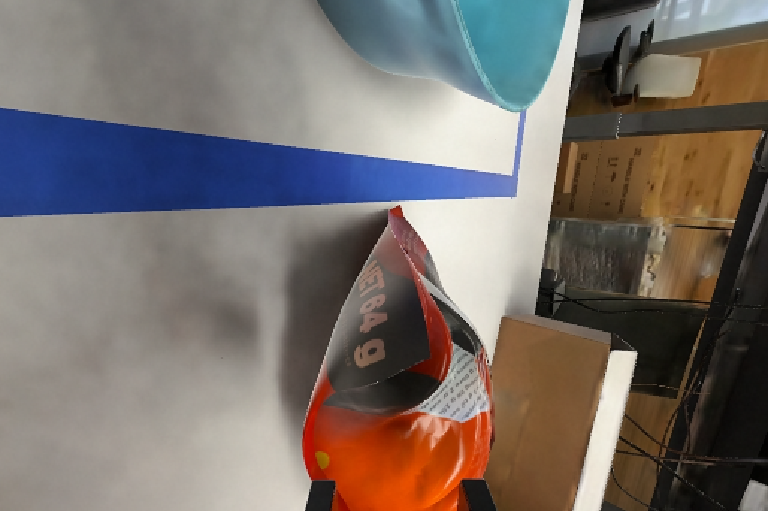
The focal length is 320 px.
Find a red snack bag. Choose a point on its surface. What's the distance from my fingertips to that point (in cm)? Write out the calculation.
Where the fingertips would meet: at (398, 499), depth ≈ 9.6 cm
Red snack bag: at (404, 401), depth ≈ 9.0 cm
Ahead = object depth − fingertip depth = 9.0 − 9.6 = -0.6 cm
Right of the fingertips ≈ 0.1 cm
Down from the fingertips ≈ -3.3 cm
Total distance = √(ahead² + right² + down²) = √((-0.6)² + 0.1² + (-3.3)²) = 3.4 cm
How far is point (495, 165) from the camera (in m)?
0.317
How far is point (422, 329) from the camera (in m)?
0.086
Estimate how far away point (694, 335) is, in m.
1.237
